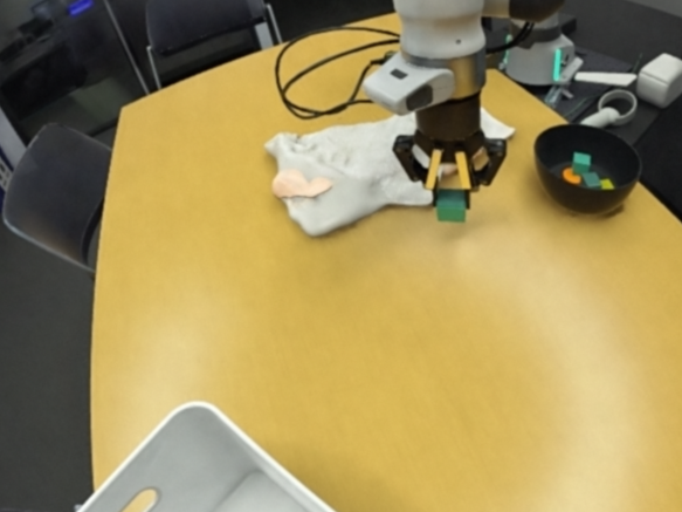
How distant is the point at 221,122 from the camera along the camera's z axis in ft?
3.383

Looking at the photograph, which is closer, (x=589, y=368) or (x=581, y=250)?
(x=589, y=368)

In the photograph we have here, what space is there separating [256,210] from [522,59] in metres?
0.711

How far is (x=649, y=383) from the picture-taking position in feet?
1.448

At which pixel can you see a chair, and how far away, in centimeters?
(63, 216), 99.2 centimeters

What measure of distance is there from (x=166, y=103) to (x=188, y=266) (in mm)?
696

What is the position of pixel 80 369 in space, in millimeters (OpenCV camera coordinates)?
(-1239, 510, 1927)

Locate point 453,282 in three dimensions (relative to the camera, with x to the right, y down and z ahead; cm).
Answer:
(14.6, 3.4, 59.6)

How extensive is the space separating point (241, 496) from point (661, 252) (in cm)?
63.7

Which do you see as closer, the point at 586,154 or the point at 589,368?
the point at 589,368

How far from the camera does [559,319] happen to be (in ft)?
1.726

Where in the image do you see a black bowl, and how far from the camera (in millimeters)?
[620, 169], 650 millimeters

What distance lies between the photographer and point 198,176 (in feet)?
2.929

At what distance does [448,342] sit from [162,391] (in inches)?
14.72

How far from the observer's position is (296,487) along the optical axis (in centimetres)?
29.9

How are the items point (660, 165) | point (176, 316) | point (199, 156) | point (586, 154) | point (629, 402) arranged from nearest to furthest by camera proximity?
1. point (629, 402)
2. point (176, 316)
3. point (586, 154)
4. point (199, 156)
5. point (660, 165)

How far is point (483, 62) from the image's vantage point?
0.434 meters

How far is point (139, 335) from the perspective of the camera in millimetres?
641

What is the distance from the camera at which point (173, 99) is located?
1208mm
